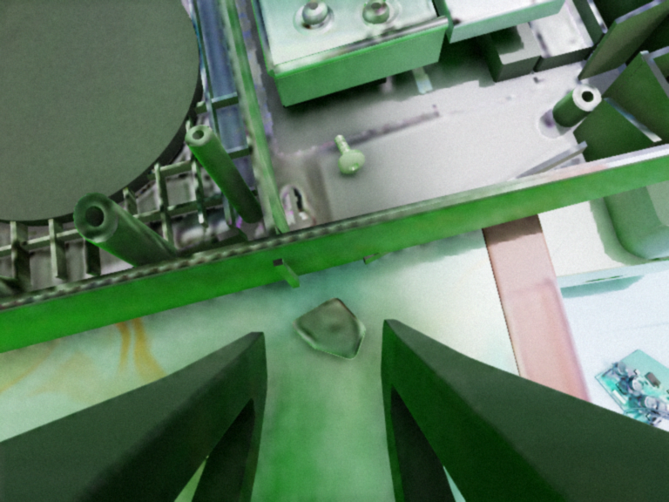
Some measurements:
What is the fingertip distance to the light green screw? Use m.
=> 0.051 metres
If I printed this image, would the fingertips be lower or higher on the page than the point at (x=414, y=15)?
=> lower
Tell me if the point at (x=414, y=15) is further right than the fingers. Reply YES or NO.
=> YES
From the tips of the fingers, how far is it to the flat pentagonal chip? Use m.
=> 0.017 metres
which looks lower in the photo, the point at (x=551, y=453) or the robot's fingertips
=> the point at (x=551, y=453)
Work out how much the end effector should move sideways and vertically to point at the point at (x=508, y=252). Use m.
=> right: 0.050 metres, up: 0.012 metres
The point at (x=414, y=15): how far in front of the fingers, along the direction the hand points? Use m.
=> 0.040 metres
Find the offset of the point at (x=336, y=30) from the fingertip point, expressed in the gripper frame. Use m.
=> right: 0.003 metres, up: 0.068 metres, forward: 0.040 metres
